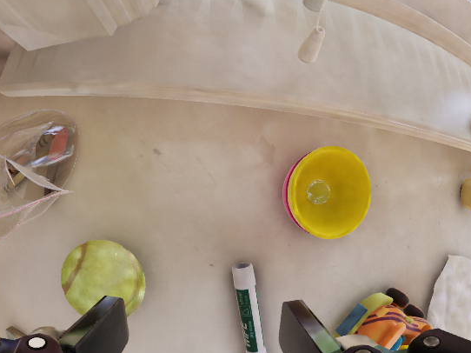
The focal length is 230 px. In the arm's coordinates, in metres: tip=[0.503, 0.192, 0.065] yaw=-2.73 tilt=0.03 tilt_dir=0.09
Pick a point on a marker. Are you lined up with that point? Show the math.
Marker: pixel (239, 270)
Where the gripper would land: (212, 258)
Gap right in the image ≈ 0.020 m
Gap up in the image ≈ -0.006 m
Image right, in the arm's axes = (cos(yaw), sin(yaw)) = (cos(-2.73), sin(-2.73)) = (-0.916, -0.400)
Image up, in the arm's axes = (-sin(yaw), cos(yaw)) = (0.400, -0.916)
Move = gap right * image right + gap up * image up = 0.020 * (-0.916, -0.400) + (-0.006) * (0.400, -0.916) = (-0.021, -0.003) m
New position = tip + move = (0.503, 0.192) + (-0.021, -0.003) = (0.482, 0.189) m
Length of the move = sqrt((-0.021)^2 + (-0.003)^2) = 0.021 m
Lined up (within 0.02 m)? 0.021 >= 0.02, so no
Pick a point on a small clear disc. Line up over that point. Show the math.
Small clear disc: pixel (318, 193)
Where the gripper would land: (212, 258)
Gap right in the image ≈ 0.077 m
Gap up in the image ≈ 0.051 m
Image right, in the arm's axes = (cos(yaw), sin(yaw)) = (cos(-2.73), sin(-2.73)) = (-0.916, -0.400)
Image up, in the arm's axes = (-sin(yaw), cos(yaw)) = (0.400, -0.916)
Move = gap right * image right + gap up * image up = 0.077 * (-0.916, -0.400) + 0.051 * (0.400, -0.916) = (-0.050, -0.078) m
New position = tip + move = (0.503, 0.192) + (-0.050, -0.078) = (0.453, 0.114) m
Length of the move = sqrt((-0.050)^2 + (-0.078)^2) = 0.093 m
Lined up before moving (within 0.02 m)? 0.093 >= 0.02, so no
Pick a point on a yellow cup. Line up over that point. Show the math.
Yellow cup: pixel (347, 172)
Where the gripper would land: (212, 258)
Gap right in the image ≈ 0.099 m
Gap up in the image ≈ 0.064 m
Image right, in the arm's axes = (cos(yaw), sin(yaw)) = (cos(-2.73), sin(-2.73)) = (-0.916, -0.400)
Image up, in the arm's axes = (-sin(yaw), cos(yaw)) = (0.400, -0.916)
Move = gap right * image right + gap up * image up = 0.099 * (-0.916, -0.400) + 0.064 * (0.400, -0.916) = (-0.065, -0.098) m
New position = tip + move = (0.503, 0.192) + (-0.065, -0.098) = (0.438, 0.094) m
Length of the move = sqrt((-0.065)^2 + (-0.098)^2) = 0.118 m
Lined up before moving (within 0.02 m)? 0.118 >= 0.02, so no
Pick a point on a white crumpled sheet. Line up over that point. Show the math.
White crumpled sheet: pixel (446, 283)
Where the gripper would land: (212, 258)
Gap right in the image ≈ 0.277 m
Gap up in the image ≈ -0.073 m
Image right, in the arm's axes = (cos(yaw), sin(yaw)) = (cos(-2.73), sin(-2.73)) = (-0.916, -0.400)
Image up, in the arm's axes = (-sin(yaw), cos(yaw)) = (0.400, -0.916)
Move = gap right * image right + gap up * image up = 0.277 * (-0.916, -0.400) + (-0.073) * (0.400, -0.916) = (-0.283, -0.044) m
New position = tip + move = (0.503, 0.192) + (-0.283, -0.044) = (0.220, 0.148) m
Length of the move = sqrt((-0.283)^2 + (-0.044)^2) = 0.286 m
Lined up before moving (within 0.02 m)? 0.286 >= 0.02, so no
